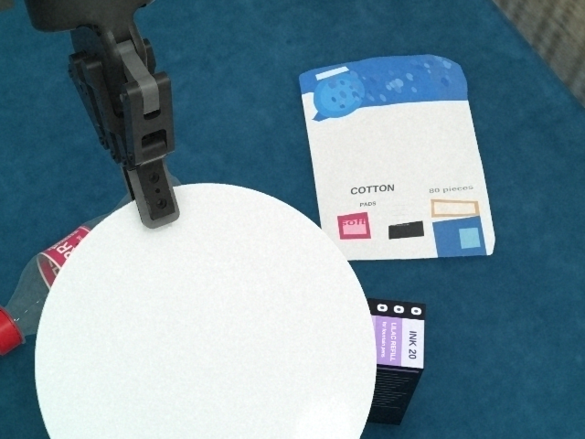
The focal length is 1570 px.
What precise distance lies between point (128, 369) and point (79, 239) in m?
0.185

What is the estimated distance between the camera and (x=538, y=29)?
1694 millimetres

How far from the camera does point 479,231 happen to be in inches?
46.27

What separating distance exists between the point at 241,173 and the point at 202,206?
0.846 feet

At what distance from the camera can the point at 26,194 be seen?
115.6 cm

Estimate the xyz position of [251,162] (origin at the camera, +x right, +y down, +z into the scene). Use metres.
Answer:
(-0.031, -0.043, 1.189)

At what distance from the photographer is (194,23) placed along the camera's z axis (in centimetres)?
124.7

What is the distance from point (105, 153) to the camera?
1.180 metres

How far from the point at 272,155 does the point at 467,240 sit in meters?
0.161

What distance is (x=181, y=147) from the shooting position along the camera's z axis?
1.189m

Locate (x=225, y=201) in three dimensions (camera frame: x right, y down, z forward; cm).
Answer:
(-4.0, -1.1, 93.1)

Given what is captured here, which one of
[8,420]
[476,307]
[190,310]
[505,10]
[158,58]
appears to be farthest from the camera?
[505,10]

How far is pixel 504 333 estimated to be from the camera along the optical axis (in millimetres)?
1140

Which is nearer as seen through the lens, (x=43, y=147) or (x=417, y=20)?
(x=43, y=147)

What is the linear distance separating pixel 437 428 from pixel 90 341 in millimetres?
300

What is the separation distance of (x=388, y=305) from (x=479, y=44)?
0.320 metres

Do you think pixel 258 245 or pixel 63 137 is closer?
pixel 258 245

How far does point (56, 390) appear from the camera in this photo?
0.890 metres

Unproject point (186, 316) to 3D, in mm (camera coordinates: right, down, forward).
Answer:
(-63, 58, 929)

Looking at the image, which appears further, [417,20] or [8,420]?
[417,20]

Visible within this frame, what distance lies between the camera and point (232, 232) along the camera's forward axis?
3.075ft

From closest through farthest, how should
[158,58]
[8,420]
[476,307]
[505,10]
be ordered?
[8,420], [476,307], [158,58], [505,10]

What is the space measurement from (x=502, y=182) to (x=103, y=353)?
0.413m
